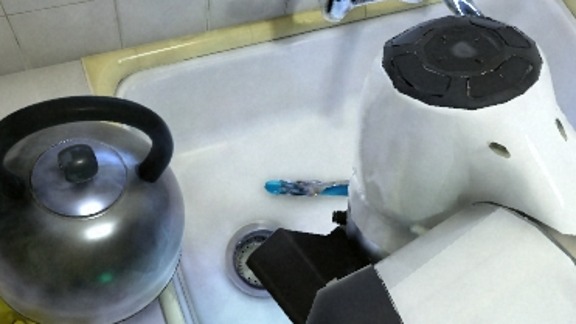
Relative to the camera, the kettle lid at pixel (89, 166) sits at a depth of 44 cm.
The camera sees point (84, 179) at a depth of 45 cm.
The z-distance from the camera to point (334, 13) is 62 cm.
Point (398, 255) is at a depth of 25 cm.
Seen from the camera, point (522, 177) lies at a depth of 23 cm.
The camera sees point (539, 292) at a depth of 21 cm.
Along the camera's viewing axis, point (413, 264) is 23 cm out.
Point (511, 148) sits 23 cm from the camera.
